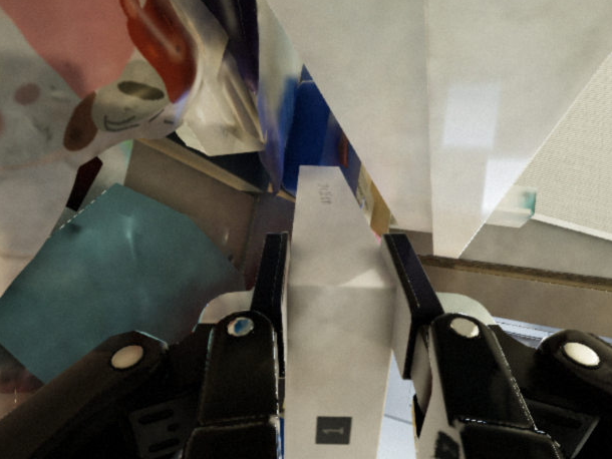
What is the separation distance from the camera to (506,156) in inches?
5.28

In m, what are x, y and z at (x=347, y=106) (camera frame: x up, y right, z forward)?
(0.068, 0.023, 0.188)

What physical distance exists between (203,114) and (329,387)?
0.13 metres

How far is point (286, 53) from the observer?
0.22 m

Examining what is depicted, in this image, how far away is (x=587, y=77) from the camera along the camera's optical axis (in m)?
0.08

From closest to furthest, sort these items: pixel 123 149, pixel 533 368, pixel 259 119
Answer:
pixel 533 368, pixel 123 149, pixel 259 119

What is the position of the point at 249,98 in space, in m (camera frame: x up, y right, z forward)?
(0.070, -0.030, 0.184)

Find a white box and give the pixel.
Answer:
(336, 352)

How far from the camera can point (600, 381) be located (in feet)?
0.18

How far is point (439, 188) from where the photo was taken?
0.633ft

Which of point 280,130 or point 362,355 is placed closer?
point 362,355

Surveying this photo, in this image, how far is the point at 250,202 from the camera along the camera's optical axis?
279mm

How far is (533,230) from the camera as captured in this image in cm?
55.5

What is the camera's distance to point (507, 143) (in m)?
0.12

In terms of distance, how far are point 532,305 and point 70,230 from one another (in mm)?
616

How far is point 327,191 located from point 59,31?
11.9 centimetres

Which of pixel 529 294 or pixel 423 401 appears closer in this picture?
pixel 423 401

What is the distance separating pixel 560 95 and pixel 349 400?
0.10m
